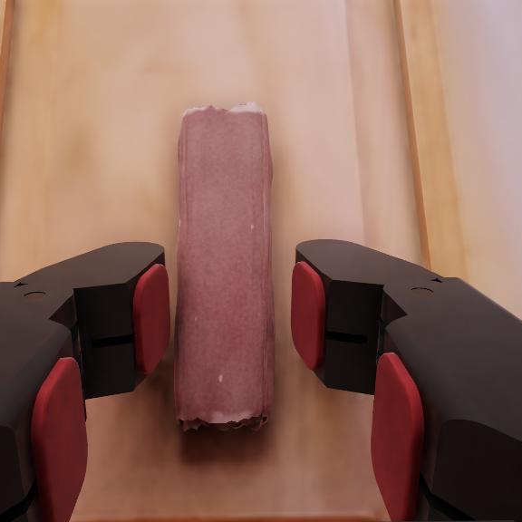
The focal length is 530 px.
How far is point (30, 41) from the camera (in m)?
0.266
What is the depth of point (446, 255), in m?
0.224
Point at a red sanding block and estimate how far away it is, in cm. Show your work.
Pixel: (211, 224)
Opposite edges: (224, 108), (224, 431)
Apparent size = 431 - 108 = 323 px
Actual size: about 13.0 cm
Depth = focal length * actual size / apparent size = 530 * 13.0 / 323 = 21.3 cm
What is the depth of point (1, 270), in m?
0.236
